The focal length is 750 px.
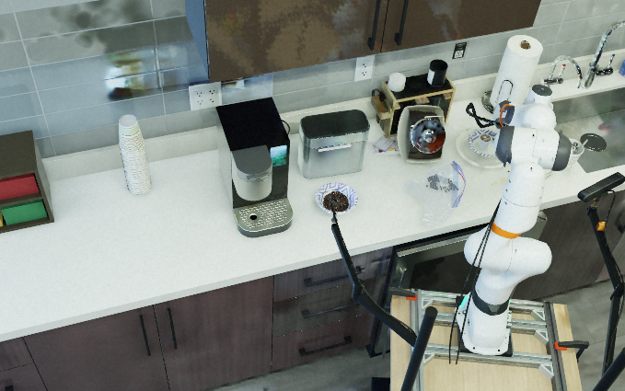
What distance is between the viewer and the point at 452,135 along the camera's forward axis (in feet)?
9.827

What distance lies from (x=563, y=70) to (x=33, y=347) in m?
2.293

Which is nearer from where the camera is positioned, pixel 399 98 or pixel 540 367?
pixel 540 367

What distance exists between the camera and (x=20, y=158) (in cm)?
242.5

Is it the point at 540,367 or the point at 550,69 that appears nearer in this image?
the point at 540,367

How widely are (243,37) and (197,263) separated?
811mm

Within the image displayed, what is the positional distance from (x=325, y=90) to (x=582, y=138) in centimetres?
120.5

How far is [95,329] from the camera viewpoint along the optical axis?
247.6 cm

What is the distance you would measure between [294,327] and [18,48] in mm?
1406

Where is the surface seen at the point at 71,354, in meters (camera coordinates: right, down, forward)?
(-0.819, 0.541, 2.539)

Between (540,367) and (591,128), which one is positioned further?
(591,128)

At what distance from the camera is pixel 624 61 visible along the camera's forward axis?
3260mm

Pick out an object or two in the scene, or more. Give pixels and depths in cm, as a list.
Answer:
- coffee machine (256, 167): 237.3 cm
- cabinet door (108, 370): 268.8 cm
- drawer (334, 272): 269.2 cm

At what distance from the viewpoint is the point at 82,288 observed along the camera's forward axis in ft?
7.986

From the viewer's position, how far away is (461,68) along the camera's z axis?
3.018 m

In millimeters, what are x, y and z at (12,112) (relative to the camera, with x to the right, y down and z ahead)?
(-995, -275, 2468)

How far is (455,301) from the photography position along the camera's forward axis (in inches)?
100.52

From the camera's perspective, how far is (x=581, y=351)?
2.470 m
